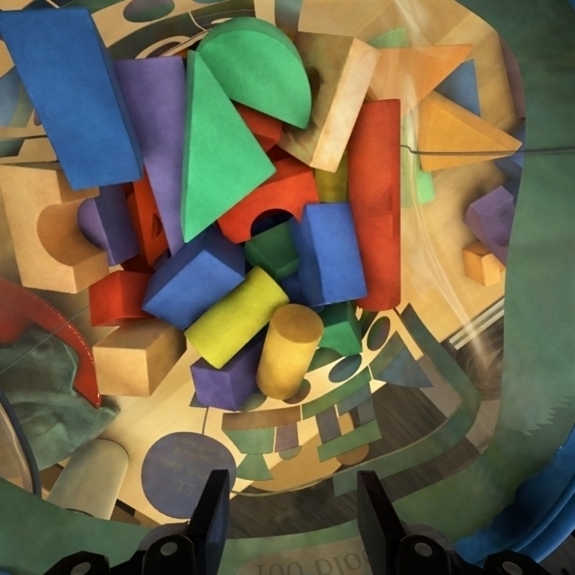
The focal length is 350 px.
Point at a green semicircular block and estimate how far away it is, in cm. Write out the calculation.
Pixel: (248, 51)
Opposite edges: (201, 40), (309, 85)
Size in the image = √((309 − 201)² + (85 − 40)²) = 117 px
Real size ≈ 6.7 cm
Distance = focal length × real size ÷ size in the image = 350 × 6.7 ÷ 117 = 20.0 cm
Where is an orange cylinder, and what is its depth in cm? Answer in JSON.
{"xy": [300, 343], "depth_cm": 23.4}
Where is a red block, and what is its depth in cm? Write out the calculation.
Pixel: (376, 216)
Opposite edges: (373, 101), (374, 311)
Size in the image = √((374 − 373)² + (311 − 101)²) = 210 px
Real size ≈ 14.8 cm
Distance = focal length × real size ÷ size in the image = 350 × 14.8 ÷ 210 = 24.7 cm
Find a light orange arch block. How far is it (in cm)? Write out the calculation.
Pixel: (24, 189)
Opposite edges: (46, 161), (62, 291)
Size in the image = √((62 − 46)² + (291 − 161)²) = 131 px
Real size ≈ 7.9 cm
Distance = focal length × real size ÷ size in the image = 350 × 7.9 ÷ 131 = 21.1 cm
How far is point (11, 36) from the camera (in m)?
0.144
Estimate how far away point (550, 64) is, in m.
0.102
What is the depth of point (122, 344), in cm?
23.7
